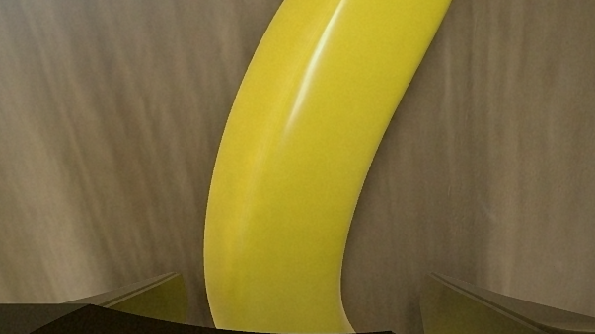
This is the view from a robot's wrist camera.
Input: Distance of the surface at (504, 95) from the lens?
a: 88 mm
b: 311 mm
c: 166 mm
Output: c
Input: For alignment with the surface at (386, 14), what lateral step should the arm take?
Output: Right: 17 mm.
Input: Please estimate how far the surface at (13, 173) lies ahead of the gripper tips along its pointing axis.
Output: 17 mm.
Input: sideways offset the surface at (13, 173) vs gripper
a: left: 70 mm
b: right: 70 mm
Output: a
Input: how far sideways is the surface at (504, 95) from the tool tip
a: right: 58 mm
b: left: 58 mm
Output: a
